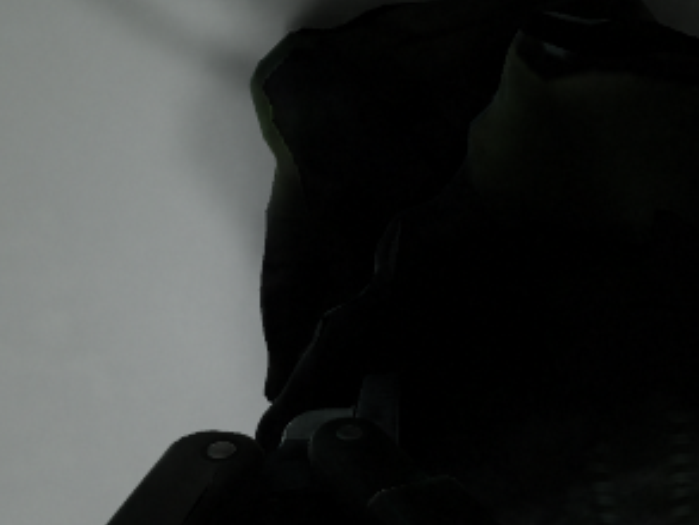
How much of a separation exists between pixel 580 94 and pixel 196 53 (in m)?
0.096

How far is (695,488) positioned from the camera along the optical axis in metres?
0.157

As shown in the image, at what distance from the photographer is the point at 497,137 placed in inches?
5.19

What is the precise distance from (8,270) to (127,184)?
0.126 feet

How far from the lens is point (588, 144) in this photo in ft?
0.395

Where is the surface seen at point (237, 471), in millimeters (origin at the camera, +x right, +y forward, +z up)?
(-15, 109, -29)

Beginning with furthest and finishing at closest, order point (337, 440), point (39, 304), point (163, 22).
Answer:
1. point (39, 304)
2. point (163, 22)
3. point (337, 440)

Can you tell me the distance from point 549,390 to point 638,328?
21 mm

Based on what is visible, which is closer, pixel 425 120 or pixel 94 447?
pixel 425 120

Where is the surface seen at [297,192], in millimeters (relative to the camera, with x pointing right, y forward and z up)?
(-10, 159, 14)

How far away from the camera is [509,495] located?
0.158m

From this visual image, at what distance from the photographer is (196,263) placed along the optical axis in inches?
7.65

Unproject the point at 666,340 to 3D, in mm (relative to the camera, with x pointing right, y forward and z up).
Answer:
(60, 141, -15)

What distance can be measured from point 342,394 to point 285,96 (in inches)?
2.26

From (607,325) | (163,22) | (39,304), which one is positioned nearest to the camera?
(607,325)

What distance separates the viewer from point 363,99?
0.147m

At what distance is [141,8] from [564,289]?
11.3 cm

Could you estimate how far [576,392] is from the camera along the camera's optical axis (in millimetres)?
144

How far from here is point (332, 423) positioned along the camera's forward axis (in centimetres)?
12.0

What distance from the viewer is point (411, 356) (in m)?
0.143

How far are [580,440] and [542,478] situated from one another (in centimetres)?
1.2

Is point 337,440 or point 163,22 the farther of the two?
point 163,22

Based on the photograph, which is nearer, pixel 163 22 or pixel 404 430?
pixel 404 430
